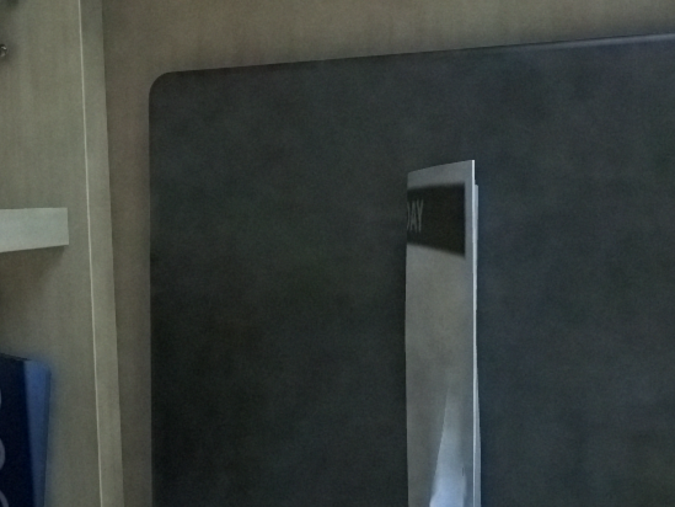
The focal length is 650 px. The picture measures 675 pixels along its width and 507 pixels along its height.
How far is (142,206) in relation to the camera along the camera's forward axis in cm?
30.6

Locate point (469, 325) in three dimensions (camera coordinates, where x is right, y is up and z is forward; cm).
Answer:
(3.1, -1.6, 14.9)

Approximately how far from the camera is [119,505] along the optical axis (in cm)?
32.2

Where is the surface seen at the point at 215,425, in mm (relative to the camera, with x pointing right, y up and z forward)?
(-48, -68, 277)

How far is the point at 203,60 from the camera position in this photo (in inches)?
11.23

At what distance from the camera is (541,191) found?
0.704 ft

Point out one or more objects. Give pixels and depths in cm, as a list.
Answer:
- blue rectangular card [1,437]: 33.0 cm

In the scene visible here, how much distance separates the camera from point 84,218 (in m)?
0.302

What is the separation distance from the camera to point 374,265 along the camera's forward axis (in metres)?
0.242

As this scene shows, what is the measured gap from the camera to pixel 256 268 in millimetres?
262

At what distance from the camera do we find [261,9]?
0.271 meters
